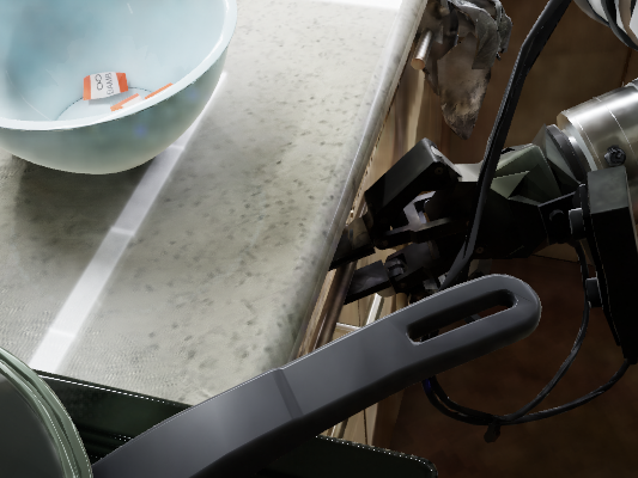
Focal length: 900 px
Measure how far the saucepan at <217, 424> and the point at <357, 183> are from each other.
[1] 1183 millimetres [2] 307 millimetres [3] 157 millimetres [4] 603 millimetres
2
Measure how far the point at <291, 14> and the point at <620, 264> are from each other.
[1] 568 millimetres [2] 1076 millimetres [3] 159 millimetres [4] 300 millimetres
4
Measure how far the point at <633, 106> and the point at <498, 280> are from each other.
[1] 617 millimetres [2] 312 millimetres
2
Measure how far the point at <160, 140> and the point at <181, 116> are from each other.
20 millimetres
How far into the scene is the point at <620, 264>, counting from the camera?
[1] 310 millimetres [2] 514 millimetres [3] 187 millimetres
2
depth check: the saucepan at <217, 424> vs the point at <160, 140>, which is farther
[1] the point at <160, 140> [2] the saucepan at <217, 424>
1
